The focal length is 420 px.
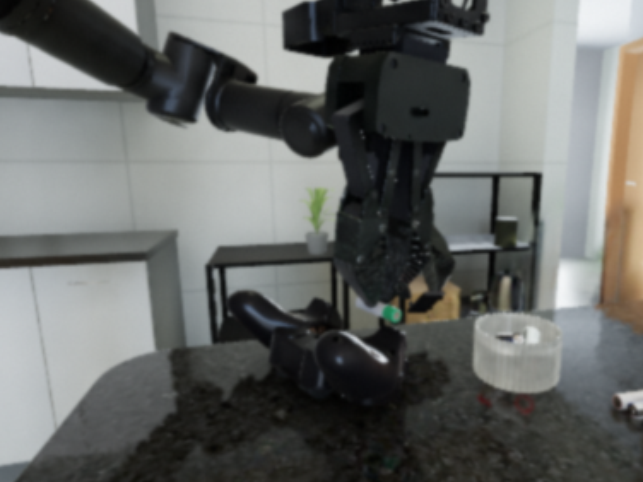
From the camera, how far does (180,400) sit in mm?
323

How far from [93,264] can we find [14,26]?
1.338 metres

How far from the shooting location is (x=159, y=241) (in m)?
1.899

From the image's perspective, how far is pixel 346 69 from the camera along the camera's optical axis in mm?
253

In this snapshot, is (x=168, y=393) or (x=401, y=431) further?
(x=168, y=393)

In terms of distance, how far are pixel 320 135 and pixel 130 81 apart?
0.284m

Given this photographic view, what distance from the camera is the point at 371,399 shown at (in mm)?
279

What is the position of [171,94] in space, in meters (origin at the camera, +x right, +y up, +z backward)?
(-0.210, 0.221, -0.675)

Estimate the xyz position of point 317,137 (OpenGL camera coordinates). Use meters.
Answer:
(0.005, 0.139, -0.563)

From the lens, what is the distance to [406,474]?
0.225m

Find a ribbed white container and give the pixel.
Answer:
(513, 363)

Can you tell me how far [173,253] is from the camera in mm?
2166

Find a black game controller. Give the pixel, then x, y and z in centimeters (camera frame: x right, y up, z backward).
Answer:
(348, 370), at (2.0, -7.6, -24.8)

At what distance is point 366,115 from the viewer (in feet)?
0.783

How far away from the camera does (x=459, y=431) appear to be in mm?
255

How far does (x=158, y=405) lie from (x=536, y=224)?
2016 millimetres

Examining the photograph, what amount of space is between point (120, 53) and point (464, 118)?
507 millimetres

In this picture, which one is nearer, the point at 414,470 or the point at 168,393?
the point at 414,470

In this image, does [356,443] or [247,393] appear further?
[247,393]
